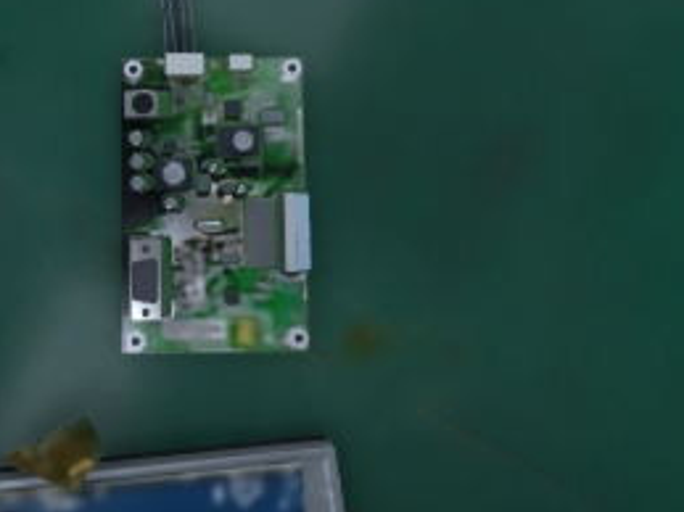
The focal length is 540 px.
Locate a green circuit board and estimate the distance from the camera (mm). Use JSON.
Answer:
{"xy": [194, 275], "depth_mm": 210}

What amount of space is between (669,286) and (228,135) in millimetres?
182

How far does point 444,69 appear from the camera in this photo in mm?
229

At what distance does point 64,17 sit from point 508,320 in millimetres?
212

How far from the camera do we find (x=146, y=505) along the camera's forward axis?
0.209m

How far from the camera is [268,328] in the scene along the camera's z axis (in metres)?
0.223

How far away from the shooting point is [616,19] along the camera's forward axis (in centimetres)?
24.8

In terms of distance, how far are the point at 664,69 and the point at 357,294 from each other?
154mm

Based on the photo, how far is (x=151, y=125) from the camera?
7.62 inches

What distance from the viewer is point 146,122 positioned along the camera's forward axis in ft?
0.632

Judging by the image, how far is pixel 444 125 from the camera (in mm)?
233

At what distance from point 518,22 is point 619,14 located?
0.041m

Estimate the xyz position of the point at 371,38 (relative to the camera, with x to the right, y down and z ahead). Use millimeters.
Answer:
(11, -90, 217)

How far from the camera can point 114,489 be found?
20.4cm

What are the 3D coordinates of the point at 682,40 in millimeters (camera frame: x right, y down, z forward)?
(130, -94, 258)
